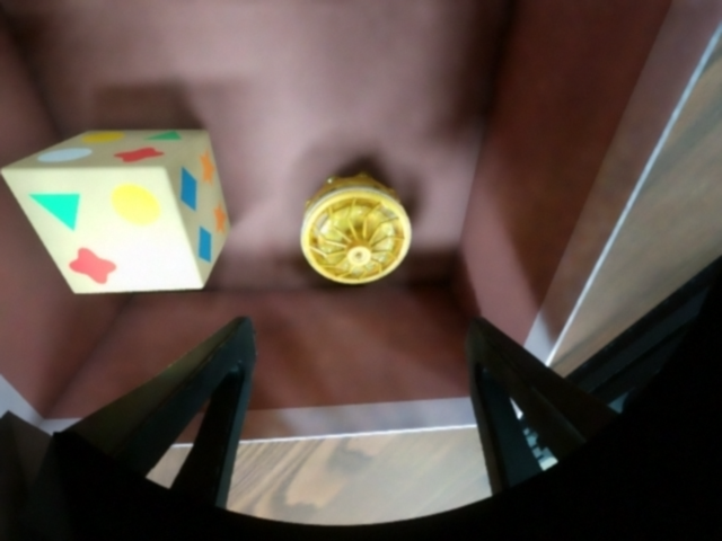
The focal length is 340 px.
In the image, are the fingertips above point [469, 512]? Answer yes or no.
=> Yes.
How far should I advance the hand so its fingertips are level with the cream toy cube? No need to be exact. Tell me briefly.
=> About 3 cm, forward only.
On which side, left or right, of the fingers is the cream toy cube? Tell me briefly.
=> Left!
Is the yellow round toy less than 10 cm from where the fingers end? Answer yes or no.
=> yes
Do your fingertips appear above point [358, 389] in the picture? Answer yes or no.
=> Yes.
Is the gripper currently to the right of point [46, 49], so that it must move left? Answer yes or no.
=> yes
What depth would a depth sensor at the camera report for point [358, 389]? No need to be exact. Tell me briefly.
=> Depth: 15 cm.
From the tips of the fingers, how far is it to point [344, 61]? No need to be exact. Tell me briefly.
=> Point [344, 61] is 11 cm away.
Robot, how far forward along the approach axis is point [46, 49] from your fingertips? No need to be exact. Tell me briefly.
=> 8 cm or so.
